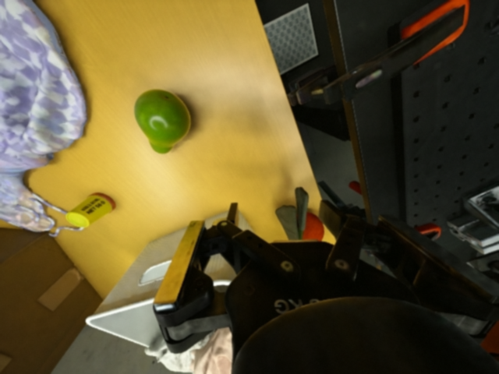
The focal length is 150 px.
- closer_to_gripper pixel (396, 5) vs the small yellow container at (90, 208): pixel (396, 5)
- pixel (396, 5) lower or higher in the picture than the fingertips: higher
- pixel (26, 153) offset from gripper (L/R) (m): left 0.368
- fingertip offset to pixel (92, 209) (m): left 0.330 / down 0.058 / forward 0.098
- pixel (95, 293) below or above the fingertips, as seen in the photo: below
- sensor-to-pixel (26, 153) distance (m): 0.224
